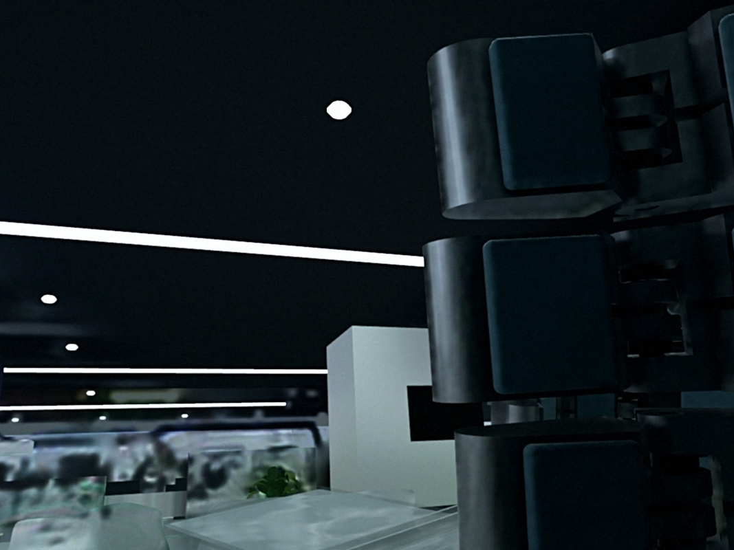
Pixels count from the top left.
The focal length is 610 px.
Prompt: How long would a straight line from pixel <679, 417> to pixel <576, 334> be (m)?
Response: Around 0.022 m, point to point.

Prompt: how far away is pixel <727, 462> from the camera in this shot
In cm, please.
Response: The camera is 8.7 cm from pixel <727, 462>.

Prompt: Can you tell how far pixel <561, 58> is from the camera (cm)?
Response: It's about 8.6 cm away.

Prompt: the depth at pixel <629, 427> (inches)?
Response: The depth is 3.4 in.

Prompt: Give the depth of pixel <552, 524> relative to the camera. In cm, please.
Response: 7.8 cm from the camera.

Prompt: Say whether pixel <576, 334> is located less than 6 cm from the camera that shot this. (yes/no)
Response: No.

